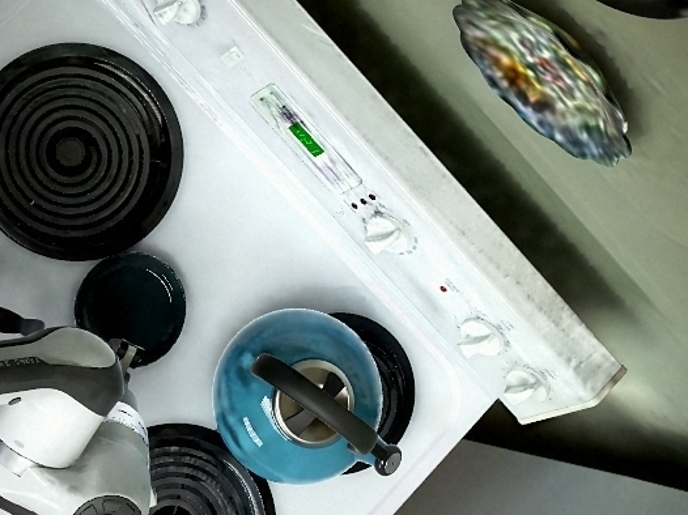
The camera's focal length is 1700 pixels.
Before I do anything, I need to know how wide the blue kettle at (243, 395) is. (Unit: feet) Answer: Roughly 0.6 feet.
How far from the camera would you say the stove knob at (539, 391) is (feet)? Answer: Roughly 6.2 feet.
From the stove knob at (539, 391), how far is the blue kettle at (243, 395) (feet)? Answer: Roughly 1.1 feet.
